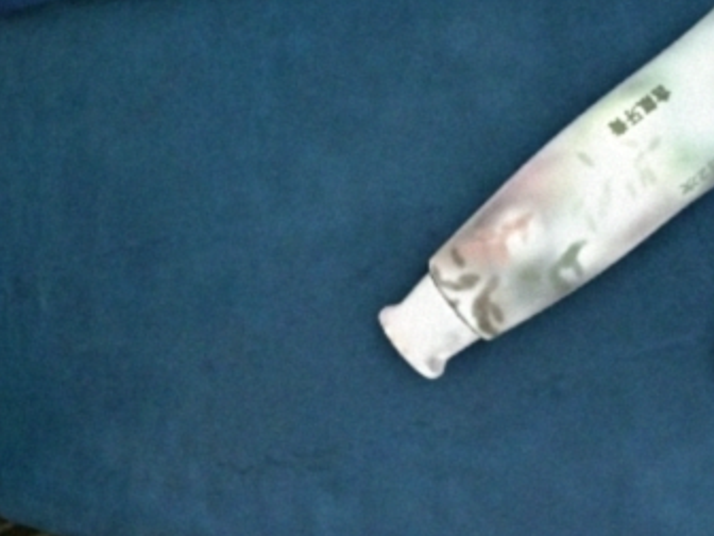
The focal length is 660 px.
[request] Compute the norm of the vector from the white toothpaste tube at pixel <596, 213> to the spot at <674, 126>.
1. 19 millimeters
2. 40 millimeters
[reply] 2
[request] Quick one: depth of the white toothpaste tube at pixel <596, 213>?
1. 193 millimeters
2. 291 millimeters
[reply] 1
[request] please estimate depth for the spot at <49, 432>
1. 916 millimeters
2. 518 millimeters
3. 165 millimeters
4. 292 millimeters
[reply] 4
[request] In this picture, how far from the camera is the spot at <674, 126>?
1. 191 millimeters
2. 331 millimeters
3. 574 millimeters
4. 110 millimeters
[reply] 1
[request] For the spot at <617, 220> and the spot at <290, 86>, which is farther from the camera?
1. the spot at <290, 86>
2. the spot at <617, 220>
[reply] 1
